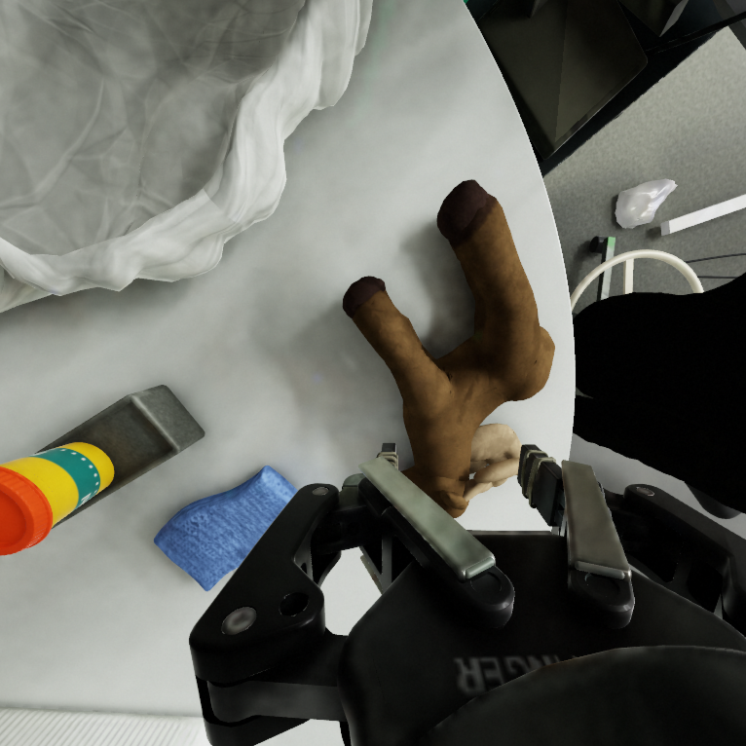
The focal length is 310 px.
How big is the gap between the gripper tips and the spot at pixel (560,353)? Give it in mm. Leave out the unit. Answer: 133
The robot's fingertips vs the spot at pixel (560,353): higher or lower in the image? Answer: lower
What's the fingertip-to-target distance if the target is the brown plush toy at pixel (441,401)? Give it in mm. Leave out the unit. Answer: 35
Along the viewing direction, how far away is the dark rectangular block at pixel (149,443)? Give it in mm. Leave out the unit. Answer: 214
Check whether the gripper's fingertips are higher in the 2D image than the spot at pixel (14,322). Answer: no
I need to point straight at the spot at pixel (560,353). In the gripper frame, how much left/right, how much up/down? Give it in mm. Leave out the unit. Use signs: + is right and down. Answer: (94, -46)
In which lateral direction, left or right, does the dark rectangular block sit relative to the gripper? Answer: left
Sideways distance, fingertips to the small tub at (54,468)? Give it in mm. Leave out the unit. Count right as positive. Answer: -229
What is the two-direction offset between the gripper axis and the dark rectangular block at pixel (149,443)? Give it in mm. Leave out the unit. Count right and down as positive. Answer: (-200, 11)
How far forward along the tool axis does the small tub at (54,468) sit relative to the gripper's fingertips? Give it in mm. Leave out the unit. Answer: 20
